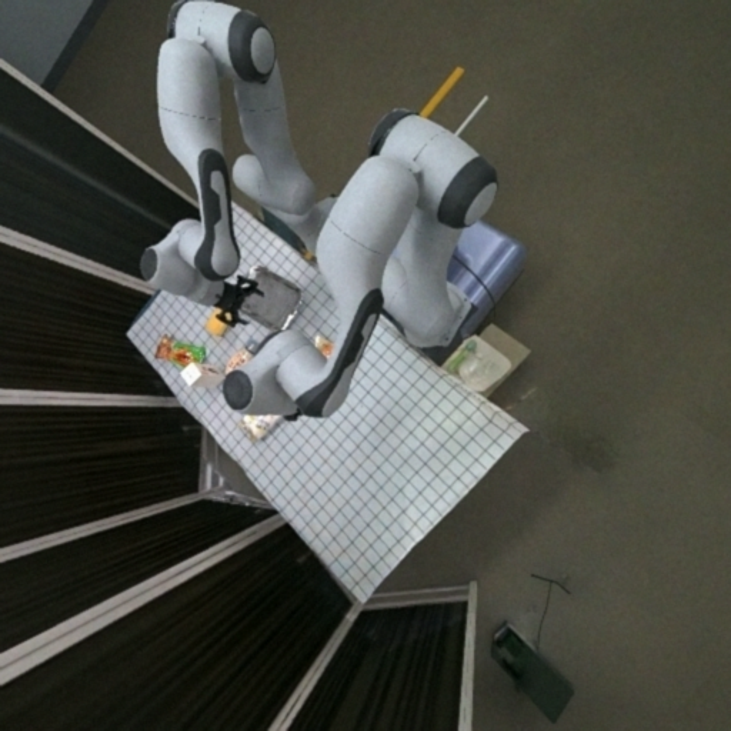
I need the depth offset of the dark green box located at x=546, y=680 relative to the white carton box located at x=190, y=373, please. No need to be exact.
0.3 metres
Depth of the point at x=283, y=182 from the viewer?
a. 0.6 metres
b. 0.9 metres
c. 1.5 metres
b. 0.9 metres
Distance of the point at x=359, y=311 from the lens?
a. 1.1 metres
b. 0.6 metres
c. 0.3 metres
b. 0.6 metres
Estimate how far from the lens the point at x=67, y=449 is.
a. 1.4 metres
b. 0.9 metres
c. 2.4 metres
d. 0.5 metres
a. 1.4 metres
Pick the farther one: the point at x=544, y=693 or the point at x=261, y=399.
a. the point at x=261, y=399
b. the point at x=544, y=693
b. the point at x=544, y=693
